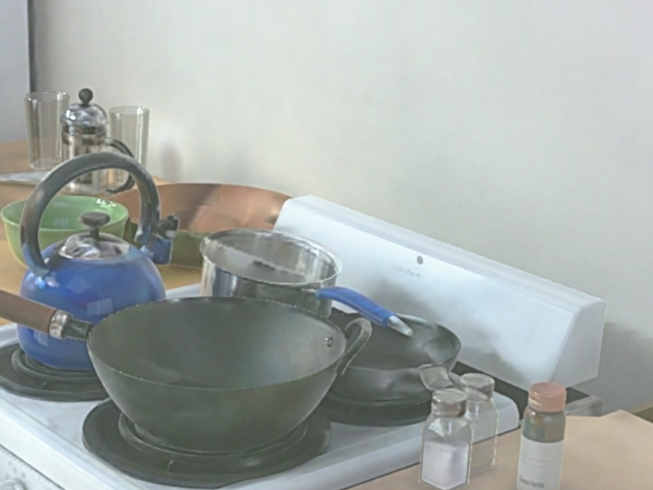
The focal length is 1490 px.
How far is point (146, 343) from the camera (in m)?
1.469
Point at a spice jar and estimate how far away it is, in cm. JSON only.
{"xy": [542, 434], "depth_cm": 134.4}
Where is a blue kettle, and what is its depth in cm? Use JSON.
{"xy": [80, 267], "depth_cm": 150.8}
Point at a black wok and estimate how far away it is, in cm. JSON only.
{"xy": [175, 368], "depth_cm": 148.0}
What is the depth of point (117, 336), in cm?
144.1
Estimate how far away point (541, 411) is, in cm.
134.1
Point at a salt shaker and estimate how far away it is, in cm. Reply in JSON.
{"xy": [444, 421], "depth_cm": 136.3}
